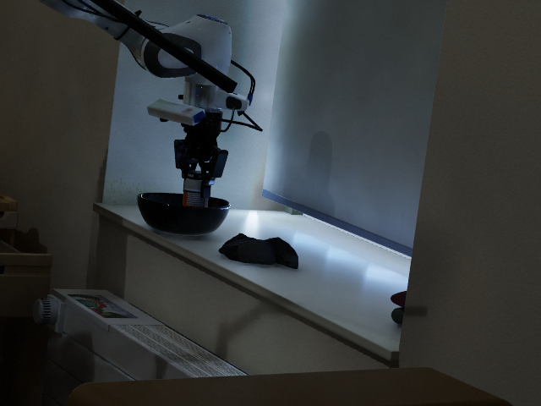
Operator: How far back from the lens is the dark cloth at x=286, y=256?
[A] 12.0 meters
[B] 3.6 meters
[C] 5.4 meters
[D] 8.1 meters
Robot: B
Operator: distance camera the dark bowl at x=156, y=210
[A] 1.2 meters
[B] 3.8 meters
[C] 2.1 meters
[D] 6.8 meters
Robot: B
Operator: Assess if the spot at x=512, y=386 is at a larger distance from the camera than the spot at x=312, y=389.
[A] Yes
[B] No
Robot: A
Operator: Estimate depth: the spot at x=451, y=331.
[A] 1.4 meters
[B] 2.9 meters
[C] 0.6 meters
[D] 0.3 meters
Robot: B
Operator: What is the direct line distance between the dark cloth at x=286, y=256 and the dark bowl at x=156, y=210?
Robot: 0.3 meters.
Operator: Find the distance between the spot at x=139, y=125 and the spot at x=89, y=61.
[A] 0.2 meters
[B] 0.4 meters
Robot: A
